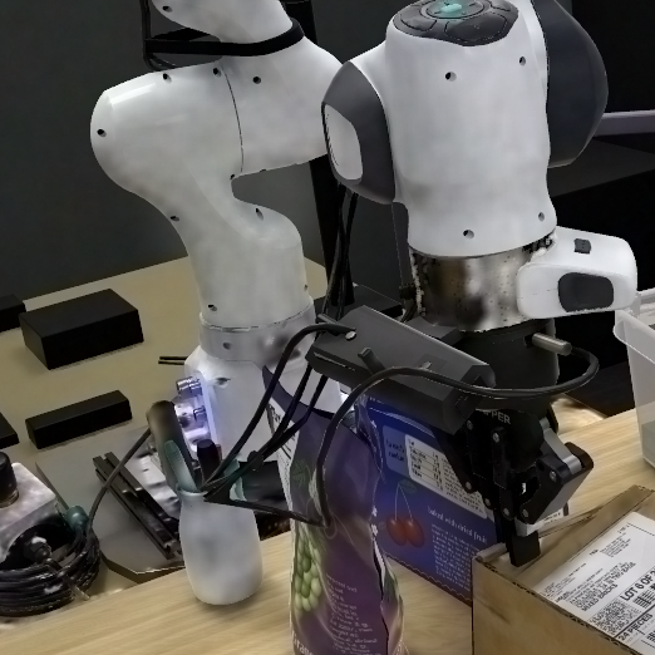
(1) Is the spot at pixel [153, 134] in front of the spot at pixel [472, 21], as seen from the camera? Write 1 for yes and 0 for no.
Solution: 0
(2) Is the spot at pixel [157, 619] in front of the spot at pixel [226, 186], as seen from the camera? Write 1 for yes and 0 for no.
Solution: 1
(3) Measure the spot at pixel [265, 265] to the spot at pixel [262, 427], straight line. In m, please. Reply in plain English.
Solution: The distance separating the spot at pixel [265, 265] and the spot at pixel [262, 427] is roughly 0.167 m.
